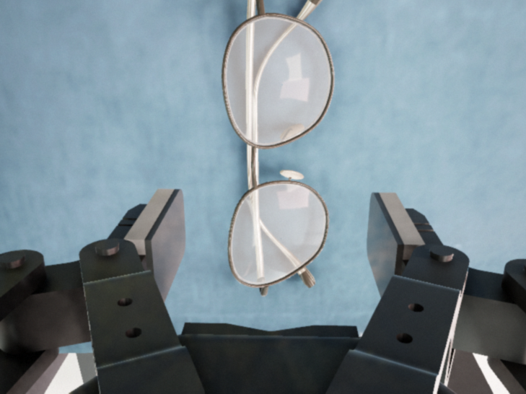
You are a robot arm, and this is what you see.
- How far to the left or right of where the gripper is pointing is the eyeglasses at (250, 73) (inches)?
- left: 0.5 inches
- Relative to the gripper, how far over to the left or right is the spot at (29, 85) (inches)?
- left: 4.4 inches
- How far is it from the fingertips to the spot at (94, 182) (inches)?
- 4.9 inches
- Estimate the left/right move needed to align the gripper with the spot at (90, 138). Measure in inches.
- left: 3.5 inches
